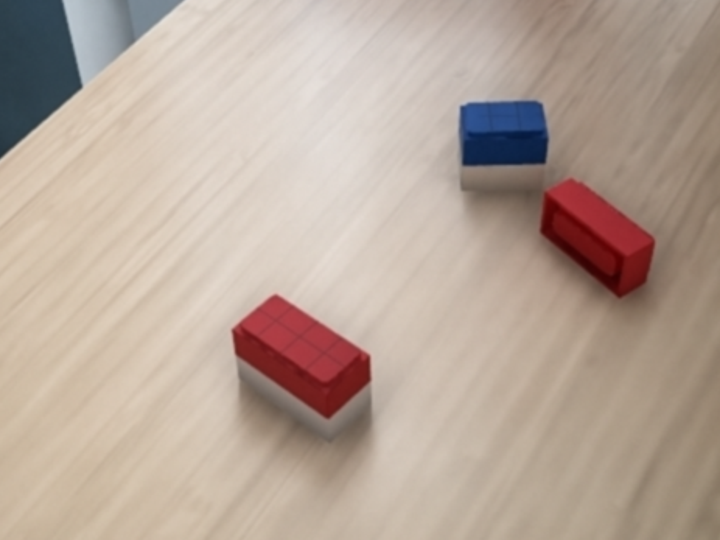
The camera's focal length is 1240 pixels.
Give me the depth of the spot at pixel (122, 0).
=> Approximately 47.6 inches
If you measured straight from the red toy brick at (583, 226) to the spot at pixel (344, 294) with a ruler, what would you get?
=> Approximately 2.6 inches
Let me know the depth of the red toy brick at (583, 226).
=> Approximately 13.1 inches
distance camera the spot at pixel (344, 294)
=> Approximately 13.1 inches
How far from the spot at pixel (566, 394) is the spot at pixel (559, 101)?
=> Approximately 4.6 inches
